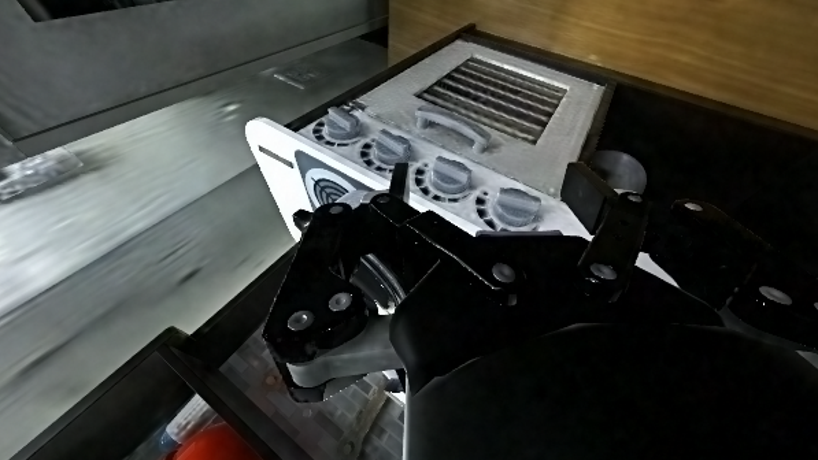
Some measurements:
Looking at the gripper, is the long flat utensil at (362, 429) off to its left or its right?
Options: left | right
left
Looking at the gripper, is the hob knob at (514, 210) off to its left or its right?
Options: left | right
right
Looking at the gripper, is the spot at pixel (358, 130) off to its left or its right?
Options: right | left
left
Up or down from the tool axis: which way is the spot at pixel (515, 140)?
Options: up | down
down
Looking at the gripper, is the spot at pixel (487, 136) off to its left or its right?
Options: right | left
right
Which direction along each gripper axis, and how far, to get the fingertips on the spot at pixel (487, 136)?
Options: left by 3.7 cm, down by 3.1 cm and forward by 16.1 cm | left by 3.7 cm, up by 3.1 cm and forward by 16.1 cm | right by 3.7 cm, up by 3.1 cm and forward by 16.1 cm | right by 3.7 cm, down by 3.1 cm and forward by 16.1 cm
right by 3.7 cm, down by 3.1 cm and forward by 16.1 cm
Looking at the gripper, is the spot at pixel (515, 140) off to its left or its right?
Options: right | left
right
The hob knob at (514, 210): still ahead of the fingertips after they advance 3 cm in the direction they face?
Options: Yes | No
Yes
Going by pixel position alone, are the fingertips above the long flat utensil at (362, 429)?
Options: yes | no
yes
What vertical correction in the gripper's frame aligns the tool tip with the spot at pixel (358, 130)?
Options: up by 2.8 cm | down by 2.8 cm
down by 2.8 cm
